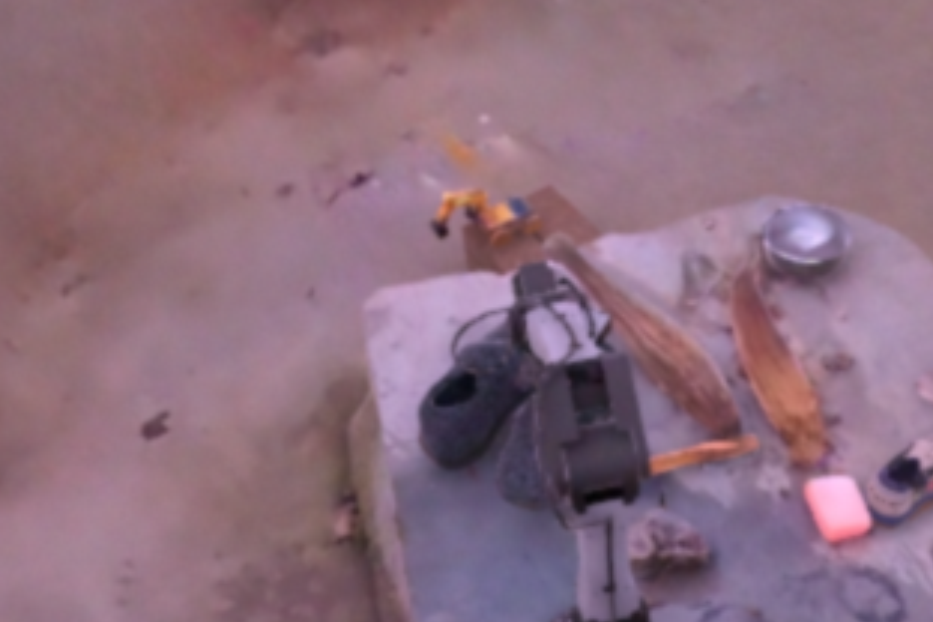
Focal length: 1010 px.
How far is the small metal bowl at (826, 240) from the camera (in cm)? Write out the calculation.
True span ≈ 14.2 cm
Opposite edges: (763, 240), (852, 240)
Apparent span = 852 - 763 = 89 px
Depth = focal length × true span / apparent span = 1010 × 14.2 / 89 = 161.1 cm
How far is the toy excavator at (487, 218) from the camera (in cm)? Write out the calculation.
True span ≈ 20.6 cm
Opposite edges: (440, 211), (540, 226)
Apparent span = √((540 - 440)² + (226 - 211)²) = 101 px
Depth = focal length × true span / apparent span = 1010 × 20.6 / 101 = 206.0 cm
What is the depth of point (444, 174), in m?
2.450
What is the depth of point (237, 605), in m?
1.694
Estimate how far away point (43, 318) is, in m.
2.237
